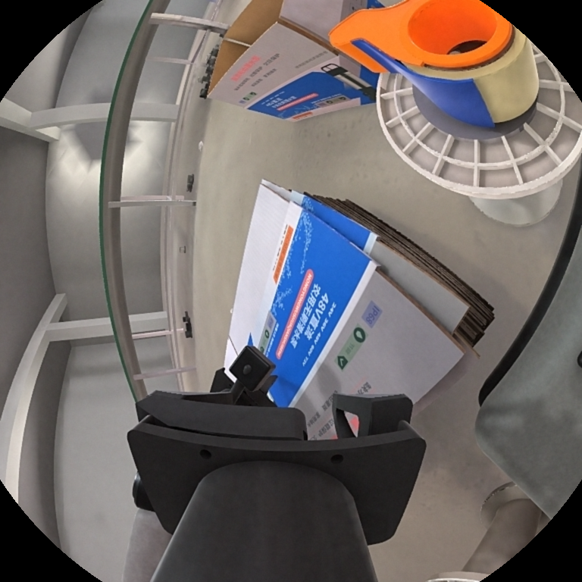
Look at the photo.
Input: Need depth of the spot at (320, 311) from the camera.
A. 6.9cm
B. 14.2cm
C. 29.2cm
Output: C
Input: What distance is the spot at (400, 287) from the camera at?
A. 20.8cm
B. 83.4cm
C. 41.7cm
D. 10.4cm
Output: A
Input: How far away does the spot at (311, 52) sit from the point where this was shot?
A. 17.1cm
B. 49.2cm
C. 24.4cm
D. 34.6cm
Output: C
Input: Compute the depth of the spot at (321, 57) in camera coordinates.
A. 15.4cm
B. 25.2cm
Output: B
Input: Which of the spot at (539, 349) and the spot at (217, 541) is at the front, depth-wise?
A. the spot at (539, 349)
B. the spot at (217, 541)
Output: B
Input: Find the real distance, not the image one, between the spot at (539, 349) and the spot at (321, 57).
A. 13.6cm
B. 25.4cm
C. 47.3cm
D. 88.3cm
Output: C
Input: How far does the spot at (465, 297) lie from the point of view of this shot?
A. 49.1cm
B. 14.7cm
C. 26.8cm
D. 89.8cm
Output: C
